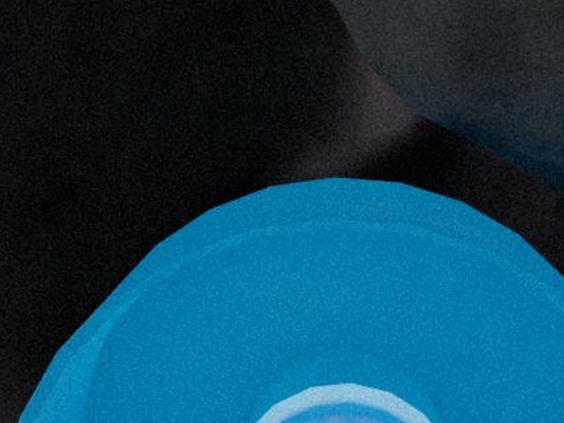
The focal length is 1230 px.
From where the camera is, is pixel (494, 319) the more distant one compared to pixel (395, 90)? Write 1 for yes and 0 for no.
1

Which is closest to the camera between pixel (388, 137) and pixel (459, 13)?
Pixel (459, 13)

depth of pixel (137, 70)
12.1 centimetres

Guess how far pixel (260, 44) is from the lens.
11.6 centimetres

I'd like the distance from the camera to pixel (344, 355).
12.2 centimetres

